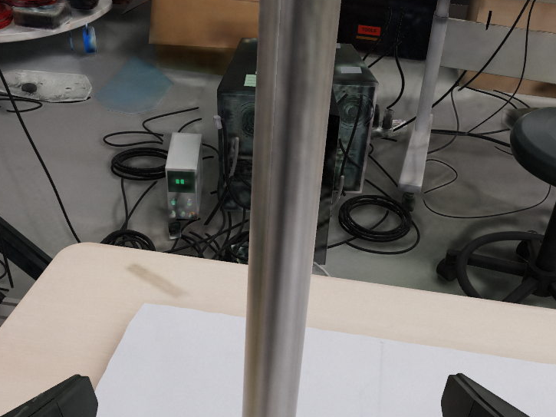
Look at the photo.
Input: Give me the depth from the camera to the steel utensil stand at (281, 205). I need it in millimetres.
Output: 173
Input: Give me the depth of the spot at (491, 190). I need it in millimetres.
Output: 1951
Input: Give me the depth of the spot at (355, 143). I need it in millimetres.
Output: 1801
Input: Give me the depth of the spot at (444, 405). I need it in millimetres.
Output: 145
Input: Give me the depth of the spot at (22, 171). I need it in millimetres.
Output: 1927
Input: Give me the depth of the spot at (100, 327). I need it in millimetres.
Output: 529
